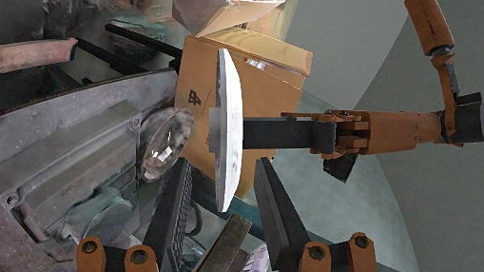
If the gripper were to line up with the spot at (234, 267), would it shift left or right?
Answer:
Right.
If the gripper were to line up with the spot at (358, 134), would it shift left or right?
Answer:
Right.
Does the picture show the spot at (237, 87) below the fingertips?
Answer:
No.
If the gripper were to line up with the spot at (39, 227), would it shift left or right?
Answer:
Left.
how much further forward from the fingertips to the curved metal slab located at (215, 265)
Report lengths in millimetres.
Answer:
30 millimetres.
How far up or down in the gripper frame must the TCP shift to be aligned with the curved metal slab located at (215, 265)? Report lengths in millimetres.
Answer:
Down 162 millimetres.
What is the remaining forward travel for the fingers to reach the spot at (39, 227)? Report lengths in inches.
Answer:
1.9 inches.
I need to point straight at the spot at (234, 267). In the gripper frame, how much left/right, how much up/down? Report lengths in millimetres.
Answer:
Right 21 millimetres and down 202 millimetres.
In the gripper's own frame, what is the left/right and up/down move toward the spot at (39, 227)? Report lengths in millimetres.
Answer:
Left 293 millimetres and down 169 millimetres.
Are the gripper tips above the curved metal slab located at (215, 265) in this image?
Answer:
Yes.
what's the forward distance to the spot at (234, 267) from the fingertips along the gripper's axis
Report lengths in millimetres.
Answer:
49 millimetres.
